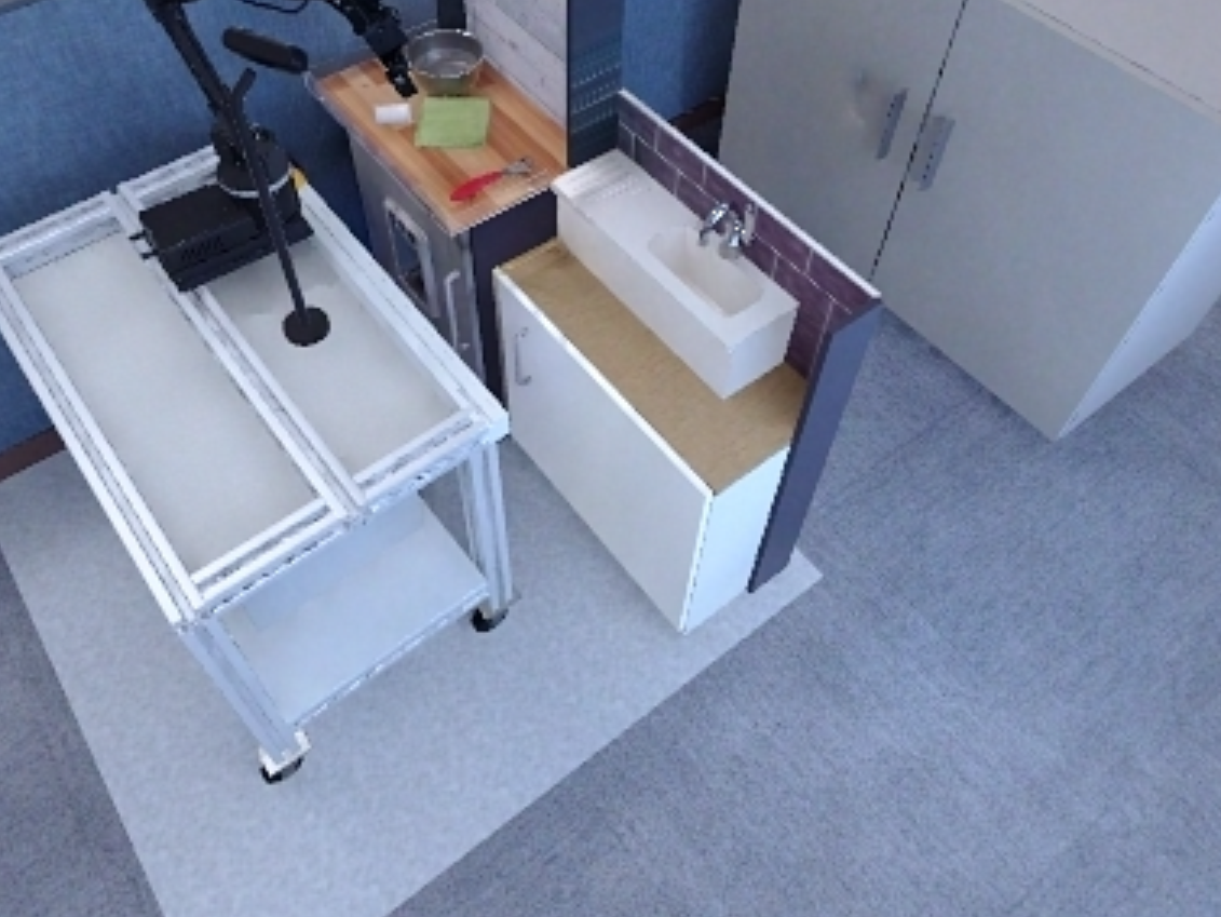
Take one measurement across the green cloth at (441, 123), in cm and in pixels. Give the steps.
Real span ~ 10.5 cm
Edges: (417, 123), (488, 123)
Apparent span = 488 - 417 = 71 px
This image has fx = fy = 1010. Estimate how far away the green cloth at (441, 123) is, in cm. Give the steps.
Distance from the camera = focal length * real span / apparent span = 1010 * 10.5 / 71 = 149.4 cm
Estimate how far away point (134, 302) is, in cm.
135.2
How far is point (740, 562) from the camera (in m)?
1.54
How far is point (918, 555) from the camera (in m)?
1.70
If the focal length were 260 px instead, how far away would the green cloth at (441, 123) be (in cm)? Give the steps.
Distance from the camera = focal length * real span / apparent span = 260 * 10.5 / 71 = 38.5 cm
